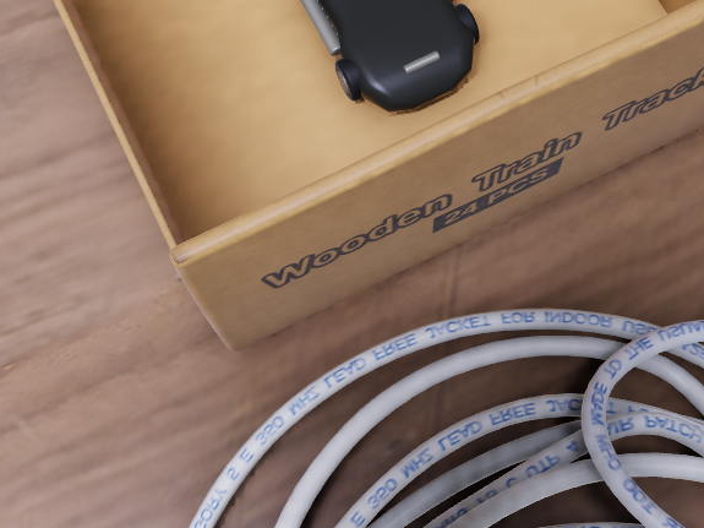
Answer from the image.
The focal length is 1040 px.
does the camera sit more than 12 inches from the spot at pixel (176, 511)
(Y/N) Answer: N
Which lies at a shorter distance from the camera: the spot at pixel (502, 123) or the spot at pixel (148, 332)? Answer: the spot at pixel (502, 123)
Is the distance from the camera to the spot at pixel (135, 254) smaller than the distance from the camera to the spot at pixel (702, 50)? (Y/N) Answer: N
